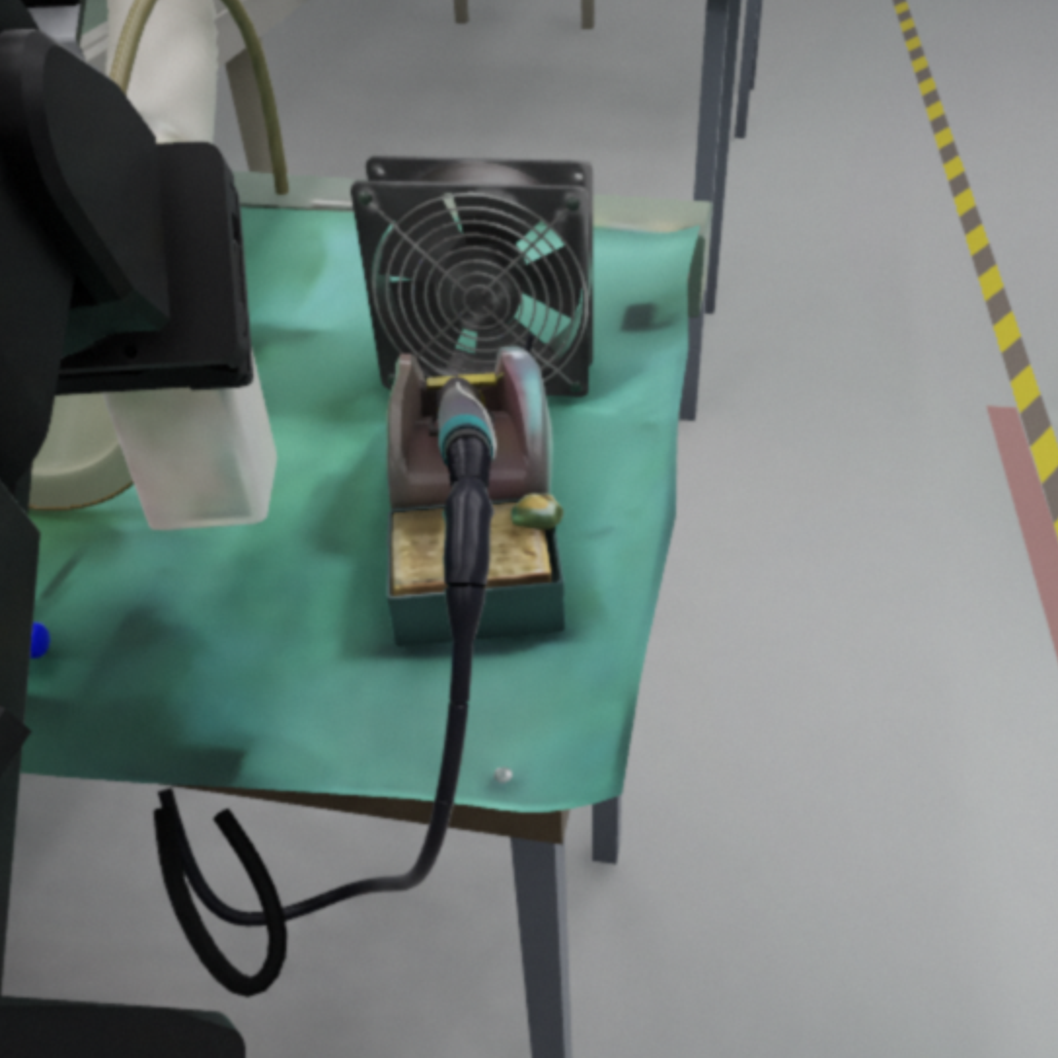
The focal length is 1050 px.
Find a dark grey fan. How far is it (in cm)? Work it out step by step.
Location: (464, 264)
Edge pixels: (364, 276), (594, 276)
Span in the image = 594 - 364 = 230 px
Actual span ~ 12.7 cm
Distance from the camera = focal length * actual span / span in the image = 1050 * 12.7 / 230 = 58.0 cm
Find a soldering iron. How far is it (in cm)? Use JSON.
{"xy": [453, 402], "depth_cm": 42.8}
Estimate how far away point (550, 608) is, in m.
0.47
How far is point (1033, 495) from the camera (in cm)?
175.2
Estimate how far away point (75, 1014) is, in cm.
12.6
